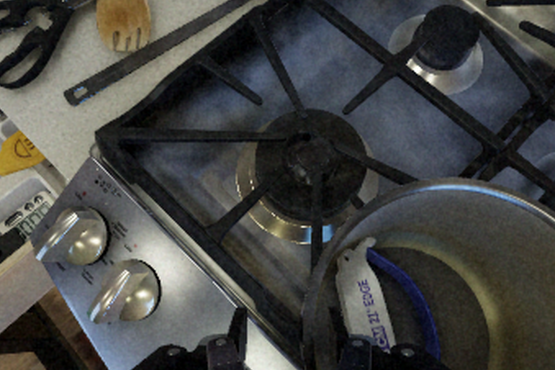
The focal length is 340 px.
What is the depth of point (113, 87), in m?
0.368
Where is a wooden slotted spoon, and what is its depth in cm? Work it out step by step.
Pixel: (112, 10)
Endpoints: (97, 13), (150, 13)
Span in the image = 150 - 97 = 53 px
Real span ≈ 5.8 cm
Depth = focal length · real span / span in the image = 340 · 5.8 / 53 = 37.2 cm
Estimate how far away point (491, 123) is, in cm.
40.6
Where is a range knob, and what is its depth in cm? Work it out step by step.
Pixel: (69, 239)
Endpoints: (72, 206), (72, 264)
Span in the image = 264 - 206 = 58 px
Real span ≈ 5.1 cm
Depth = focal length · real span / span in the image = 340 · 5.1 / 58 = 29.9 cm
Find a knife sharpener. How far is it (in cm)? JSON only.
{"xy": [359, 280], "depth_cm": 25.5}
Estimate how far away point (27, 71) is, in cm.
36.9
